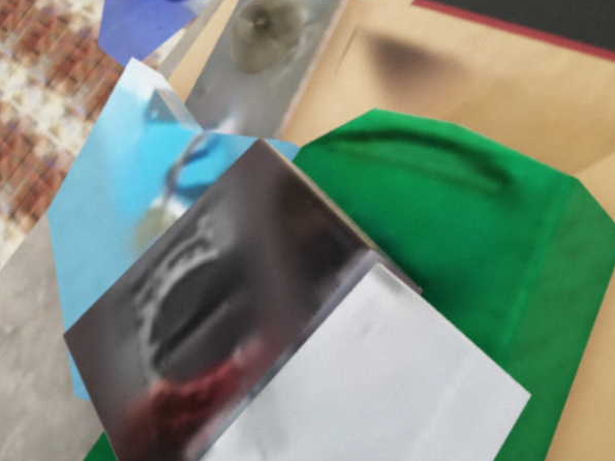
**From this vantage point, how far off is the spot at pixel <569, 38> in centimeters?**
39.0

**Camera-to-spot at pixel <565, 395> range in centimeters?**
31.2

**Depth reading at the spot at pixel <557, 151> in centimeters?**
36.6

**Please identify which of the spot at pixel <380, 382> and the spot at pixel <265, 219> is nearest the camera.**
spot at pixel <380, 382>

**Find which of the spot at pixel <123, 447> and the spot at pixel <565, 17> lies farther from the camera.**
spot at pixel <565, 17>

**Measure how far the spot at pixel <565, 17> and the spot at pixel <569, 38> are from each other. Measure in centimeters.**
1.2

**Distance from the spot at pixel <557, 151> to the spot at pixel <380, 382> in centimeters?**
13.8

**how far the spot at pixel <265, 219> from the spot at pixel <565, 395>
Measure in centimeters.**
10.8

